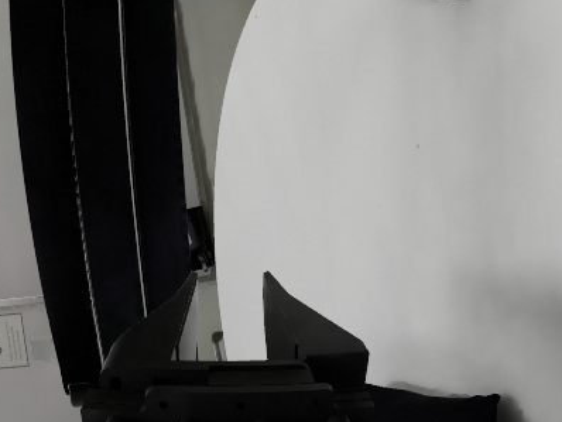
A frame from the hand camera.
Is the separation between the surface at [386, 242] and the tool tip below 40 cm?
yes
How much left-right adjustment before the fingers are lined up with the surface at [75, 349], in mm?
left: 84
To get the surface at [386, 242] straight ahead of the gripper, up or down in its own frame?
down
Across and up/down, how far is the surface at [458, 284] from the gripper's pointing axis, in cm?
right: 14.8, down: 2.8
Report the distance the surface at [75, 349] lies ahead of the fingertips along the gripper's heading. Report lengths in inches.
1.1
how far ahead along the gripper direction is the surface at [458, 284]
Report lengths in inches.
2.2
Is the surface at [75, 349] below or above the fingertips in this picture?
below
